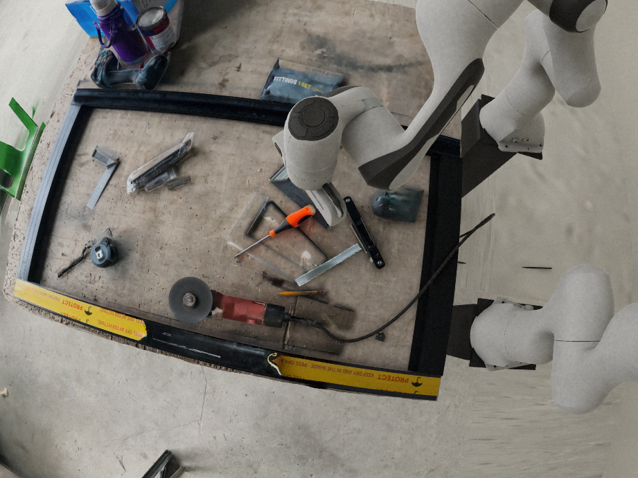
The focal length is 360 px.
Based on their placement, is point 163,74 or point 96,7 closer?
point 96,7

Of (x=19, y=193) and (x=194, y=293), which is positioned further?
(x=19, y=193)

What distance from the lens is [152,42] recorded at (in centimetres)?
88.1

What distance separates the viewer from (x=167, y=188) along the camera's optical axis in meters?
0.846

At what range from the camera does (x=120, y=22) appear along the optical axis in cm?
74.1

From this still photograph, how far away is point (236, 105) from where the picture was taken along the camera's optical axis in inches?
34.29

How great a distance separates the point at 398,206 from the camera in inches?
32.43

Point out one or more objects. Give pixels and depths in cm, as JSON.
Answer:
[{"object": "tin can", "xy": [166, 39], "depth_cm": 89.3}, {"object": "orange handled screwdriver", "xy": [296, 218], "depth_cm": 80.9}, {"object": "green slotted stand", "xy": [20, 158], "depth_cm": 130.9}, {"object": "black handle", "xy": [367, 243], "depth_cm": 81.8}, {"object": "red angle grinder", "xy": [196, 302], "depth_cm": 72.4}]

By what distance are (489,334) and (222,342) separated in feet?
1.968

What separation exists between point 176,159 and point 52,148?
0.437 meters

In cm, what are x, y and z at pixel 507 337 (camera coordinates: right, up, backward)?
(38.8, -20.1, -64.5)

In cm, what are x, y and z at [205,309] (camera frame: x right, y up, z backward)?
(-24.2, -15.0, -72.3)

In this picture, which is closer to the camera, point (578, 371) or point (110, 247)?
point (578, 371)

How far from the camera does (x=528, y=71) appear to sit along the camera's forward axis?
675 mm

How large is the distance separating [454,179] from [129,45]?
3.231ft

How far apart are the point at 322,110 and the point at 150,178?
1.881ft

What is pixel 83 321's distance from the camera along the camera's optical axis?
0.743 m

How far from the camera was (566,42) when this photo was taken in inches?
19.02
